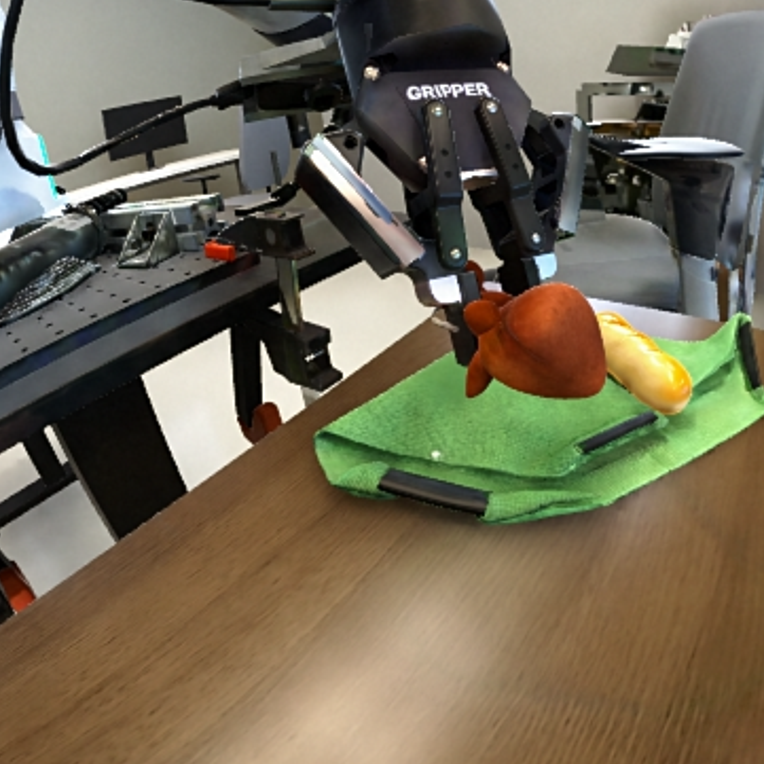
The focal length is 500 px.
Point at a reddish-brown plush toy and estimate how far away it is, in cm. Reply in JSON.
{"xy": [559, 331], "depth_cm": 16.2}
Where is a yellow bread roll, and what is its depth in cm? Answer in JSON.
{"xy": [631, 358], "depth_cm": 25.6}
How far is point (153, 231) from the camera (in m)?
0.38
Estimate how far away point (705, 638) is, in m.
0.13
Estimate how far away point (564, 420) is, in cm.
24.1
